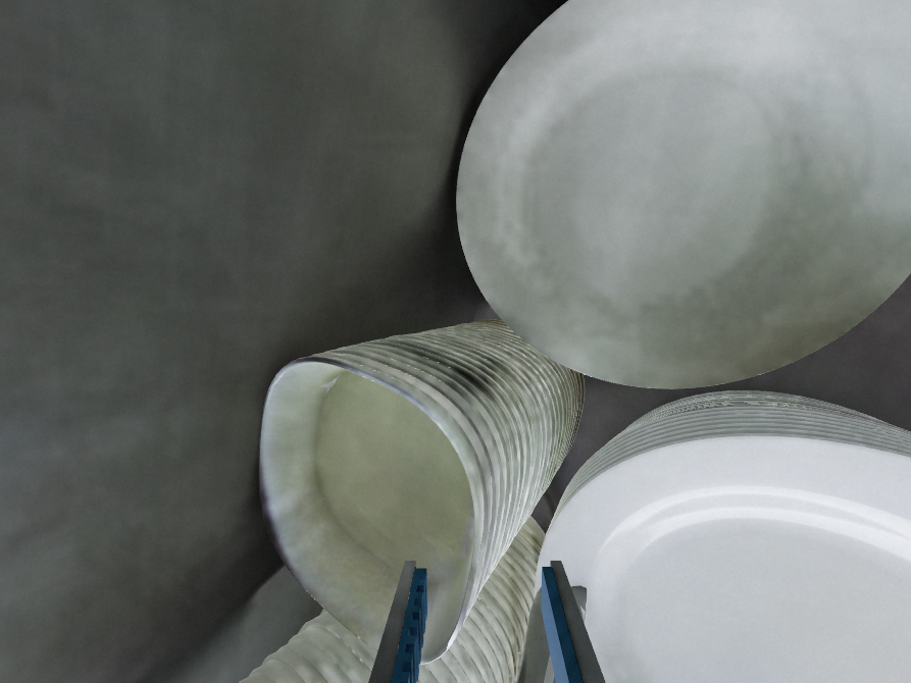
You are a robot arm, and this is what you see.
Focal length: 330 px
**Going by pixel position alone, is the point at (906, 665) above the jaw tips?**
no

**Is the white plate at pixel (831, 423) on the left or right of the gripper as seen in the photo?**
right

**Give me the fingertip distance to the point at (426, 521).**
~0.076 meters

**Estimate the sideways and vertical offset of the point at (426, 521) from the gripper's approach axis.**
0.028 meters left and 0.027 meters down

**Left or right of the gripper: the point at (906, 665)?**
right

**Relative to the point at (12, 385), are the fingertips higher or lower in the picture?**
lower

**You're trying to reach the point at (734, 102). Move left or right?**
right

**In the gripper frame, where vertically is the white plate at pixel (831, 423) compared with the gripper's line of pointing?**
0.035 meters up

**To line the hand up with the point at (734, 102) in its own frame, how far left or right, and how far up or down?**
0.145 meters right and 0.200 meters up

